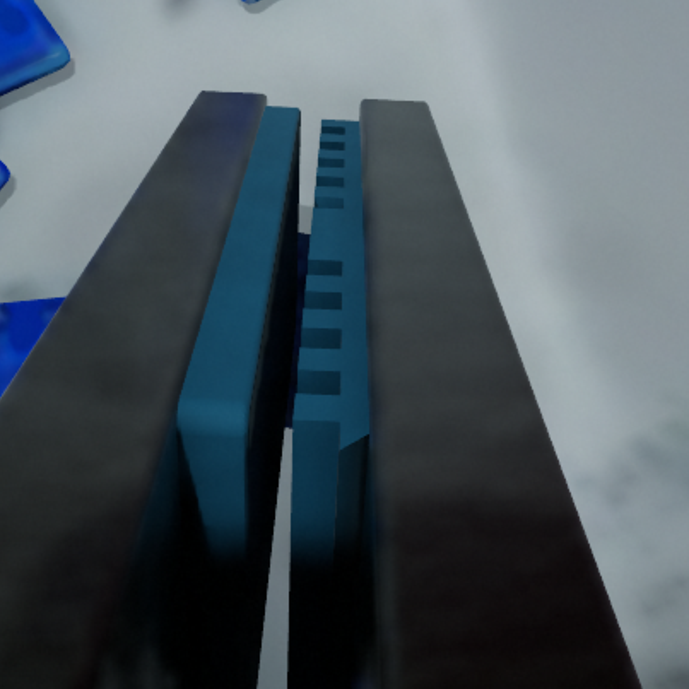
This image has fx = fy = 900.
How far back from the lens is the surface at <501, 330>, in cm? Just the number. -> 4.3
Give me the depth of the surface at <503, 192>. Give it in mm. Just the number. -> 93
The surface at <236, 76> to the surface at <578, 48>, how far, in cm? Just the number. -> 3.5
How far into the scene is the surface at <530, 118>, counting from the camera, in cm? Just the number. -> 9.1
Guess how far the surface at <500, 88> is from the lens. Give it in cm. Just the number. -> 9.3
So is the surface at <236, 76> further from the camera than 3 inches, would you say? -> yes
